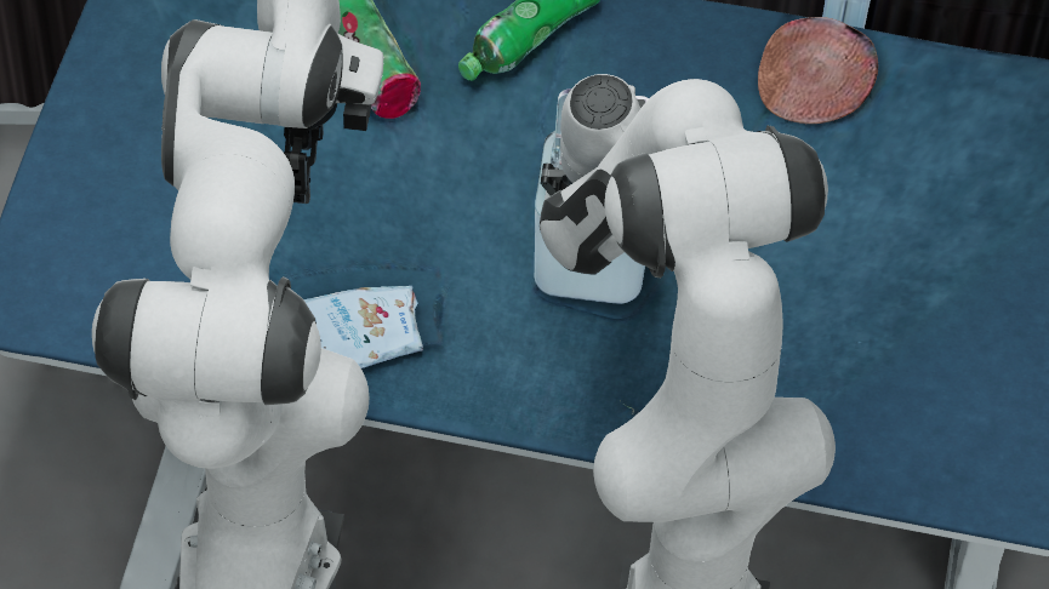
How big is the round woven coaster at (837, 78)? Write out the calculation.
True size ≈ 15.3 cm
Edges: (759, 70), (878, 70)
Size in the image = 878 − 759 = 119 px
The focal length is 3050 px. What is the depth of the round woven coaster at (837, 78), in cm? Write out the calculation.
Depth = focal length × true size ÷ size in the image = 3050 × 15.3 ÷ 119 = 392.1 cm
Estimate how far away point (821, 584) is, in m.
4.36
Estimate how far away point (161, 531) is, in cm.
436.0
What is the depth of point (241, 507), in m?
3.36
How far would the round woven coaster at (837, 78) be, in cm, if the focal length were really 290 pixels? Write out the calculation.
Depth = focal length × true size ÷ size in the image = 290 × 15.3 ÷ 119 = 37.3 cm
